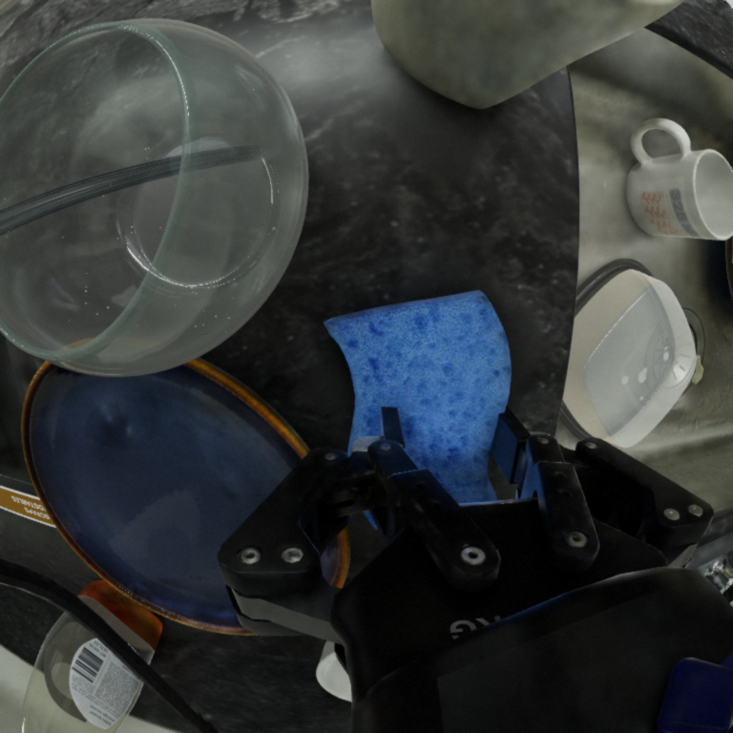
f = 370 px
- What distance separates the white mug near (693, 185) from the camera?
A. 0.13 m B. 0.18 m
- B
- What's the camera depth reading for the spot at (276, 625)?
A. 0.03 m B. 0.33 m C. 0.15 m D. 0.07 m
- D
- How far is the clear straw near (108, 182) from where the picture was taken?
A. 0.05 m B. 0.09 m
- B
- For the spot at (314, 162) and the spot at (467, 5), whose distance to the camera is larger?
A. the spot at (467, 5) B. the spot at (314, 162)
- B
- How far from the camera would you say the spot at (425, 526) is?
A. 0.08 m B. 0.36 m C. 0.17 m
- A
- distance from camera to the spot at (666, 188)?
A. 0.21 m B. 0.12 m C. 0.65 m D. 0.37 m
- A
